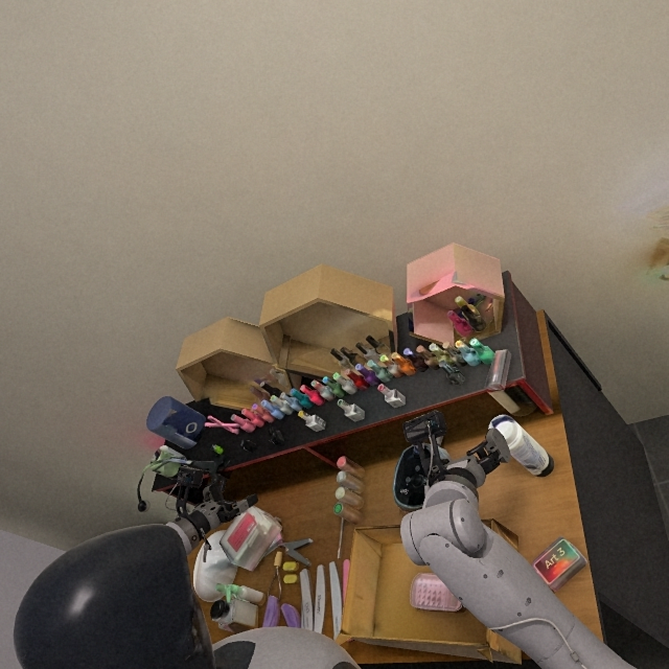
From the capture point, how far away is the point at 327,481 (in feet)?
5.281

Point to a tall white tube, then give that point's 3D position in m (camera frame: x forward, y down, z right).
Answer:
(526,457), at (1.165, 0.240, 0.375)

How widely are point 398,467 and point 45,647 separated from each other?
0.870 metres

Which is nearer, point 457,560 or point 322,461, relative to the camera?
point 457,560

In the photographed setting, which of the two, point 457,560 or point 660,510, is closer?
point 457,560

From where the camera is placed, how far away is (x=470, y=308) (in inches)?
51.27

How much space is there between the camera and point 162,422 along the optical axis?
1714 millimetres

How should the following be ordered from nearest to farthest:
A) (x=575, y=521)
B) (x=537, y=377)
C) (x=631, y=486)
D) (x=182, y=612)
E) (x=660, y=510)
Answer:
1. (x=182, y=612)
2. (x=575, y=521)
3. (x=537, y=377)
4. (x=631, y=486)
5. (x=660, y=510)

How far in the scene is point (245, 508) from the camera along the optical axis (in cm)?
132.2

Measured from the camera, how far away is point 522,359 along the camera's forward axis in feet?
3.990

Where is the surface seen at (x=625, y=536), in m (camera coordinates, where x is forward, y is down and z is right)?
(1.391, 0.472, 0.680)

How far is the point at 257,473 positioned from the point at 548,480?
0.904 metres

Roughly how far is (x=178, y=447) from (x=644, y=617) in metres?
1.307

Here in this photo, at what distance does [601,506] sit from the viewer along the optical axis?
4.316ft

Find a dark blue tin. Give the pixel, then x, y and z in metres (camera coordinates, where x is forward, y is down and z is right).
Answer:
[174,416], at (1.729, 0.238, -0.466)

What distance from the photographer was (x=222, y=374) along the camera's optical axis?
1.685 metres

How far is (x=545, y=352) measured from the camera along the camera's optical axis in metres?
1.386

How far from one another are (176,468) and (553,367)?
1072mm

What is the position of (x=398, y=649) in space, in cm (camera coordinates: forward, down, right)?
(123.2, 65.2, 13.3)
